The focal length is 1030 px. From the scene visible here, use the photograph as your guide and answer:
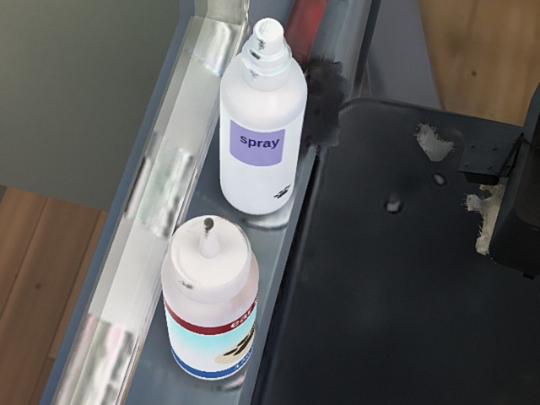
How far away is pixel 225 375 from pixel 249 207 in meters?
0.111

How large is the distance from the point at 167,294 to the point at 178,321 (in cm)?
2.2

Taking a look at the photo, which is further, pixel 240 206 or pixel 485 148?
pixel 485 148

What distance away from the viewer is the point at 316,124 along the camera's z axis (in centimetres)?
69.1

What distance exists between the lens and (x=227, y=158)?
0.620 meters

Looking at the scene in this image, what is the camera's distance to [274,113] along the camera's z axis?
0.558 m

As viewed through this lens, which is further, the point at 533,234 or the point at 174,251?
the point at 533,234

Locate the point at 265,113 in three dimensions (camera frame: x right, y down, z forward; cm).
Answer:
(-0.3, -4.8, 55.7)

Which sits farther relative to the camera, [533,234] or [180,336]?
[533,234]

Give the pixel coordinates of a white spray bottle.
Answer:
[275, 119]

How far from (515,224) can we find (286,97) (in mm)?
178

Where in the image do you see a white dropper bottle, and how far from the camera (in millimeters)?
(197, 337), 551 millimeters

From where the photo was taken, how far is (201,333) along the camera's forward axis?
54.4cm

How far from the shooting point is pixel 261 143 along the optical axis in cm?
58.2

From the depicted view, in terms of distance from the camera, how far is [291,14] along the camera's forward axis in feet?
2.390

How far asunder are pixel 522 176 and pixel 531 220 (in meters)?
0.030

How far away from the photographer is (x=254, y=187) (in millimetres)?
634

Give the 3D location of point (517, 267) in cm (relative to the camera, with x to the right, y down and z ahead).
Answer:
(16.5, 4.3, 68.5)

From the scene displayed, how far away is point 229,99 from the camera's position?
1.848ft
